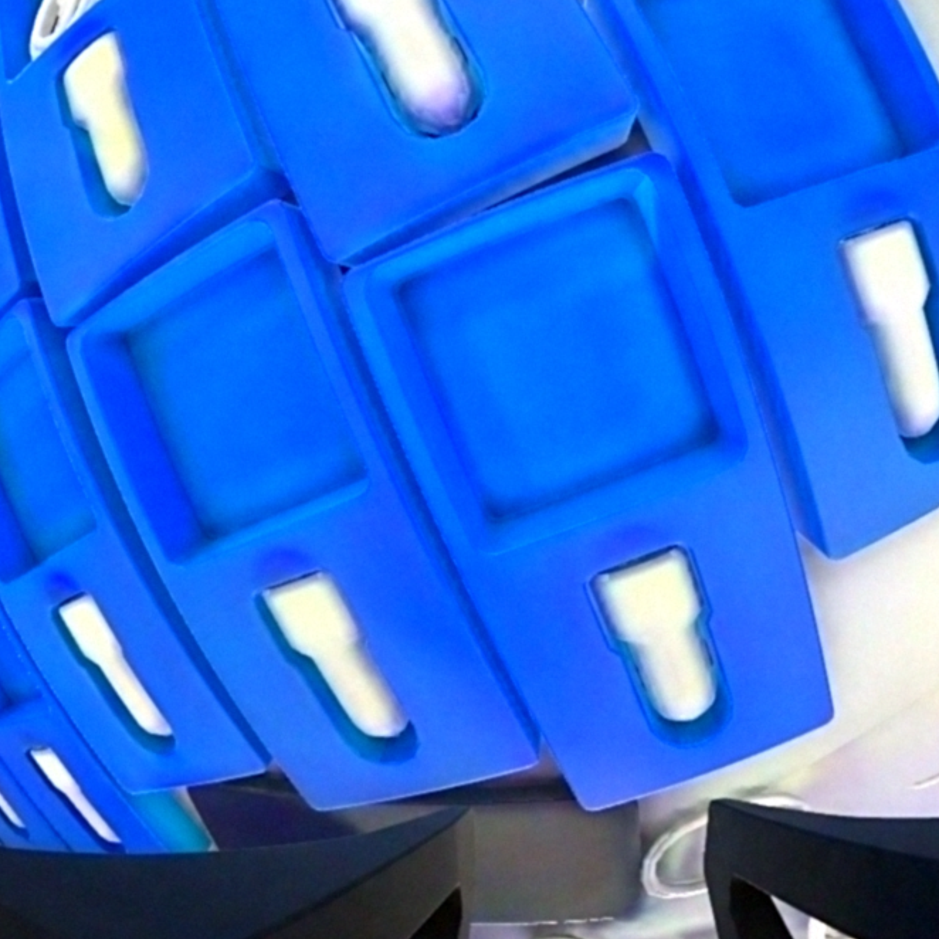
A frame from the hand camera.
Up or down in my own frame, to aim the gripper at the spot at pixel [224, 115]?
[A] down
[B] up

[B] up

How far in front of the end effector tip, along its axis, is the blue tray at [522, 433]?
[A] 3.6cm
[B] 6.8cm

[B] 6.8cm

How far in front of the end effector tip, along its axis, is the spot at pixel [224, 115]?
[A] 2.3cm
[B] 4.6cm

[A] 2.3cm

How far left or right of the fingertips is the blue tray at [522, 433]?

left: 1.4cm

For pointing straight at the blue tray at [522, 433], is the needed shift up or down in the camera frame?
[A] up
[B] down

[A] up

